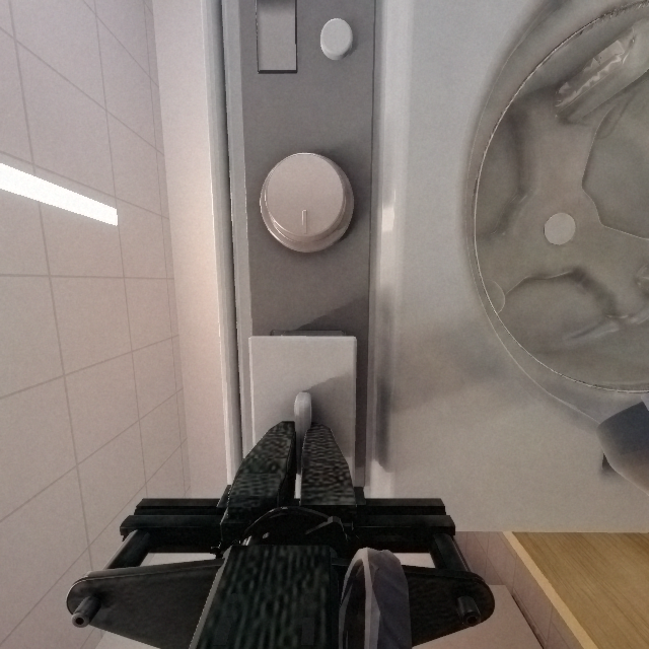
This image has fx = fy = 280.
Does the washing machine dial at pixel <293, 209> or the spot at <360, 283> sit farther from the camera?
Answer:
That's the spot at <360, 283>.
From the camera's point of view, is the spot at <399, 513> more than 200 mm away? True or false?
Answer:
False
From where this photo was taken, how far away is the spot at <231, 92>?
Answer:
Looks like 148 mm.
How far would I have to move to get from the spot at <380, 246> to the washing machine dial at pixel <293, 209> in a straight line?
Answer:
Roughly 53 mm in a straight line.
How much distance separates the camera from the spot at <496, 319>?
Answer:
Close to 176 mm.
Between the spot at <542, 287> and the spot at <380, 246>, which is at greater depth?
Answer:
The farther one is the spot at <542, 287>.
How far does the spot at <568, 321> lie from the point of view of this shot?
Answer:
265 mm from the camera.
